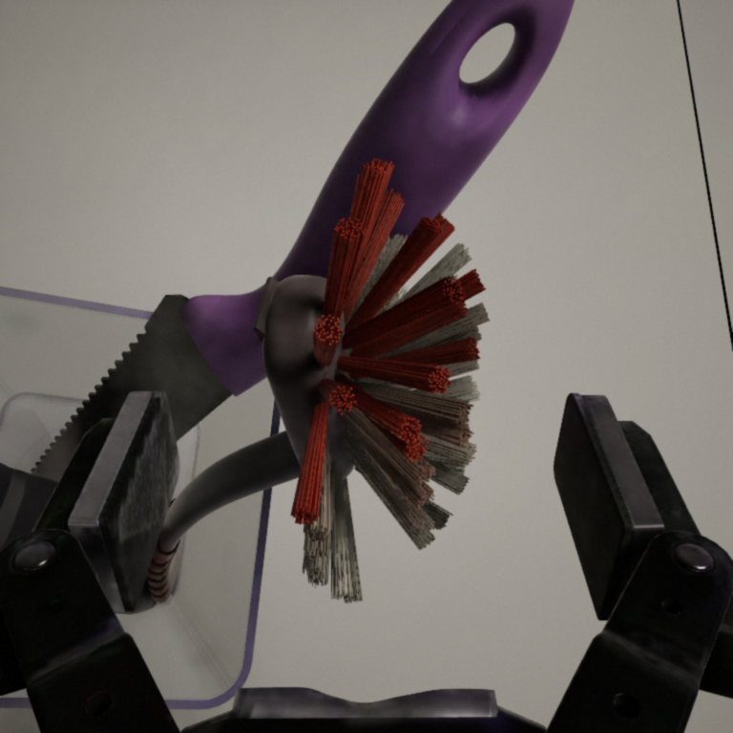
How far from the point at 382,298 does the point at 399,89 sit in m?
0.04

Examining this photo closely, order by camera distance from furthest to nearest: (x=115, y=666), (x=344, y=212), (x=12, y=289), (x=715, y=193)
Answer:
(x=715, y=193), (x=12, y=289), (x=344, y=212), (x=115, y=666)

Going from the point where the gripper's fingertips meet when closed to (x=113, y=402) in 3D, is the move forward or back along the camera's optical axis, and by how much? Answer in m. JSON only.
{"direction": "forward", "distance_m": 0.076}

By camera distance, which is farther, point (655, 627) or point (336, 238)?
point (336, 238)

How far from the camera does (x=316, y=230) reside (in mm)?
169

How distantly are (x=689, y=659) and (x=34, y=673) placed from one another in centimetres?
7.8

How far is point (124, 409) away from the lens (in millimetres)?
132

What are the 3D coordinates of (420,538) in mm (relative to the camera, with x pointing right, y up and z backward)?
(12, -38, -159)

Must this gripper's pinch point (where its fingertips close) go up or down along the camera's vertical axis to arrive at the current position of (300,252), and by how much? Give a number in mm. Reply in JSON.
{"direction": "up", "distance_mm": 36}

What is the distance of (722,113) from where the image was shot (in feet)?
1.71

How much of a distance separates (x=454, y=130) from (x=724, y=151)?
0.46 metres

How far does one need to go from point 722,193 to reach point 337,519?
459mm

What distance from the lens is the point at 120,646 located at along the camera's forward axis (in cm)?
8.3

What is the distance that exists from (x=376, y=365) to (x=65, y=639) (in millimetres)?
66

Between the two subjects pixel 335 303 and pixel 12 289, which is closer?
pixel 335 303

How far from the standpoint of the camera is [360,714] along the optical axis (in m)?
0.08

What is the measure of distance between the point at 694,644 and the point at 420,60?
0.11m

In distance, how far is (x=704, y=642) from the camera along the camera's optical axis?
8.9 cm

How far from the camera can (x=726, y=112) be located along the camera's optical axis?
523mm

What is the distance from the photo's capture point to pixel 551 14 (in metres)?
0.13

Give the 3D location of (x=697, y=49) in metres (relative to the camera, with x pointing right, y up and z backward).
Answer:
(0.242, 0.232, -0.525)

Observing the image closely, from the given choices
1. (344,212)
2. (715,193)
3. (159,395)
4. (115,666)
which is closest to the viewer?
(115,666)

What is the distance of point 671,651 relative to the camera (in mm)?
88

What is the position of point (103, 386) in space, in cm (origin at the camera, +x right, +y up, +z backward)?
(-8.2, -0.6, -22.4)

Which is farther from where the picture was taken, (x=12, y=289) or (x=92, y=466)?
(x=12, y=289)

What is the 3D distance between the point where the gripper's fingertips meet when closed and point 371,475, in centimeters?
1.5

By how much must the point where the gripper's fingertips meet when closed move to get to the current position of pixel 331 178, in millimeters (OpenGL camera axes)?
(-8, 51, -10)
